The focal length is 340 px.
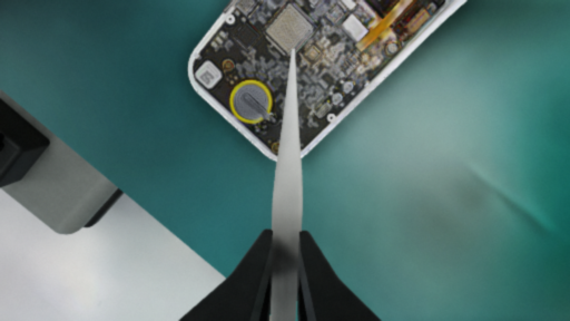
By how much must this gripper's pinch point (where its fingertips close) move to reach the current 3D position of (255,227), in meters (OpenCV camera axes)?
(-0.017, 0.010, 0.074)

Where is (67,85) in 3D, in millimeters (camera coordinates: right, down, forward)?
(-112, -39, 173)

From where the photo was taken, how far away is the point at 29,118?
719 millimetres

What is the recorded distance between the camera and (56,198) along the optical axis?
2.499 ft

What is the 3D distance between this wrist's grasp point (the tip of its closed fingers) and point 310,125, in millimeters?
67

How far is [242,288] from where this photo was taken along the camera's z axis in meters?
0.07

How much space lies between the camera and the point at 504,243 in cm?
18.7

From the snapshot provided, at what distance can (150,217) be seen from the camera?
3.193 feet

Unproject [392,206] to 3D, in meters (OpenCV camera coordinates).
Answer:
(0.059, 0.025, 0.184)

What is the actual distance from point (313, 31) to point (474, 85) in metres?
0.09

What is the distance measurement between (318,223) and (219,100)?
8.5cm

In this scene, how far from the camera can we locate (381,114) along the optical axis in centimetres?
17.2

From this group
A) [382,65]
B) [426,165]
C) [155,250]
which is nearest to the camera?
[382,65]

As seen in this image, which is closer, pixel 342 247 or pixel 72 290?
pixel 342 247

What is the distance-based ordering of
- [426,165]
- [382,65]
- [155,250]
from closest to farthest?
1. [382,65]
2. [426,165]
3. [155,250]

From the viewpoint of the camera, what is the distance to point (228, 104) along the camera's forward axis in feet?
0.53

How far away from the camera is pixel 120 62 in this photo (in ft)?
0.56

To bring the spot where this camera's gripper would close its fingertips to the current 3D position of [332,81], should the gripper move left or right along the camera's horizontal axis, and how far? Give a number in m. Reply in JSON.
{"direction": "right", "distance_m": 0.022}

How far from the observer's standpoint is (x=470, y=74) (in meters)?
0.17

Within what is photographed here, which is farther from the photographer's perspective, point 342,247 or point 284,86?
point 342,247

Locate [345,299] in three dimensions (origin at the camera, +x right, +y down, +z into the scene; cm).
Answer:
(1.2, 2.8, 6.9)

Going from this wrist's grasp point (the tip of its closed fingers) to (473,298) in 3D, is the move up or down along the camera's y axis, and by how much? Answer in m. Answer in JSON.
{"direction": "down", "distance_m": 0.052}

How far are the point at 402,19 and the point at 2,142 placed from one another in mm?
773

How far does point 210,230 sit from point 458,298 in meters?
0.15

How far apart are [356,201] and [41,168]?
807mm

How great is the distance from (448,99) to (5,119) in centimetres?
81.7
